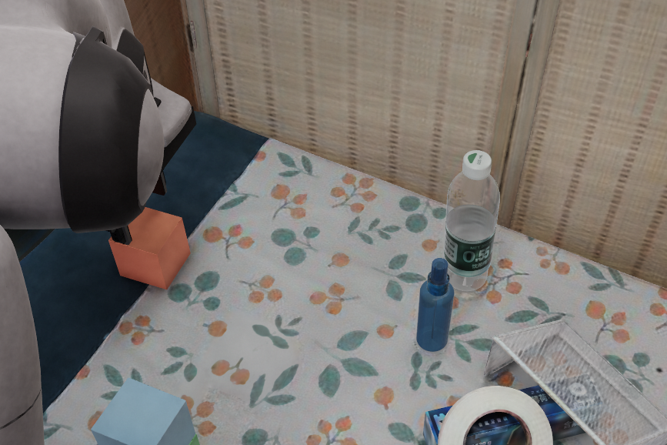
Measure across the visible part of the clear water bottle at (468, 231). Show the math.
Real size ~ 6.2 cm
Edges: (445, 229), (494, 234)
Size in pixels = sqrt((494 - 445)**2 + (234 - 229)**2) = 49 px
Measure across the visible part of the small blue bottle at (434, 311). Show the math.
Real size ~ 4.1 cm
Edges: (418, 310), (451, 313)
Size in pixels = sqrt((451 - 418)**2 + (313 - 310)**2) = 33 px
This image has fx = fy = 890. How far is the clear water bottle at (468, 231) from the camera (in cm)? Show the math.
Depth = focal length * real size / size in pixels = 890 * 6.2 / 49 = 112.6 cm
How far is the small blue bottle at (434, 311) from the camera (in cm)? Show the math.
Depth = focal length * real size / size in pixels = 890 * 4.1 / 33 = 110.6 cm
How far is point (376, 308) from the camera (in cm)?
118.1
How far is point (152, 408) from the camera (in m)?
0.919
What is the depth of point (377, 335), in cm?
115.5
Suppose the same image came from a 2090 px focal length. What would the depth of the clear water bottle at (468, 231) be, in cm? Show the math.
Depth = focal length * real size / size in pixels = 2090 * 6.2 / 49 = 264.4 cm
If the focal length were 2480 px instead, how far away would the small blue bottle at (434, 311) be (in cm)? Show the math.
Depth = focal length * real size / size in pixels = 2480 * 4.1 / 33 = 308.1 cm
